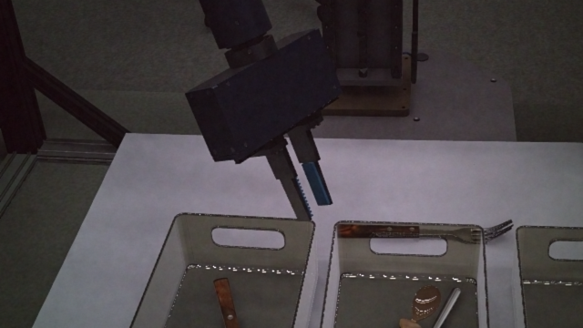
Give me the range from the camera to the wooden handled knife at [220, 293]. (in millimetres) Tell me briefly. Roughly 988 mm from the viewpoint.
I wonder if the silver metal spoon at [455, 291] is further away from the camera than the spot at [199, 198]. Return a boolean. False
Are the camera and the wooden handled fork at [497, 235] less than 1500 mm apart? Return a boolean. True
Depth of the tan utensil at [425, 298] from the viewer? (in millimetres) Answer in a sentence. It's 963 mm away.
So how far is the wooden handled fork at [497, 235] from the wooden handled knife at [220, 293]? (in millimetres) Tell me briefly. About 317 mm apart.
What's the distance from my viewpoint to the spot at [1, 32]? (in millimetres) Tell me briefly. Close to 2116 mm.
